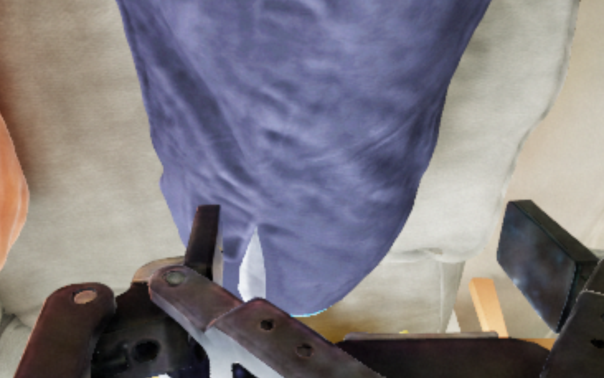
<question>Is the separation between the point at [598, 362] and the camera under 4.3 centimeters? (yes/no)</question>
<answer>No</answer>
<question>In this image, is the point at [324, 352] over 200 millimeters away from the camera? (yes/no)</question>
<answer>No</answer>
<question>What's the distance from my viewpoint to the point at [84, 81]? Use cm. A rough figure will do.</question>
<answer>37 centimeters or so.</answer>
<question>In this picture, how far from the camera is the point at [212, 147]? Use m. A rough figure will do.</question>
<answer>I'd say 0.27 meters.</answer>
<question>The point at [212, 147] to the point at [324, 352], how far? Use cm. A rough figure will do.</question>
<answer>approx 20 centimeters</answer>
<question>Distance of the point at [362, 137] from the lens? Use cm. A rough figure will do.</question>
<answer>It's 26 centimeters away.</answer>
